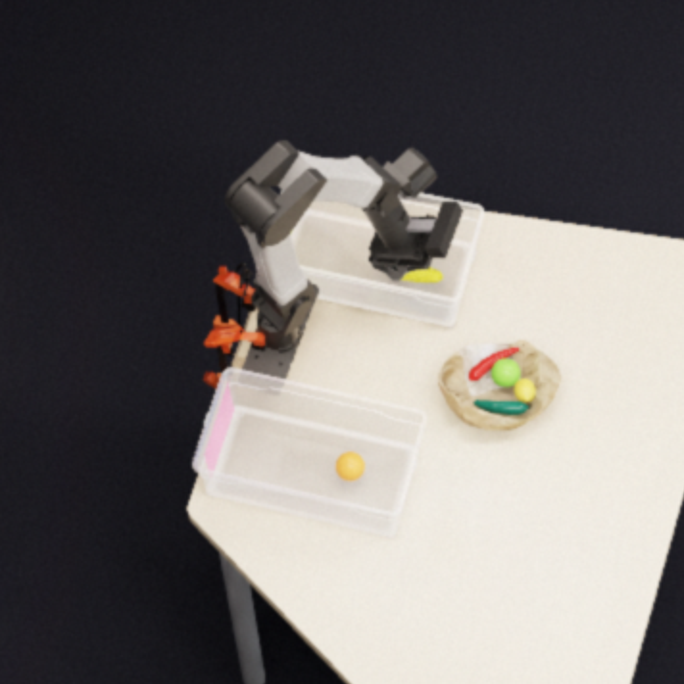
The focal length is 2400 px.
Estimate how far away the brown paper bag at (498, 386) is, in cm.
374.9
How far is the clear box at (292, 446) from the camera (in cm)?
366.1
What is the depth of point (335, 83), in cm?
492.1
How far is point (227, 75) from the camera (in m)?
4.945
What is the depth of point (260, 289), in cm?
362.3
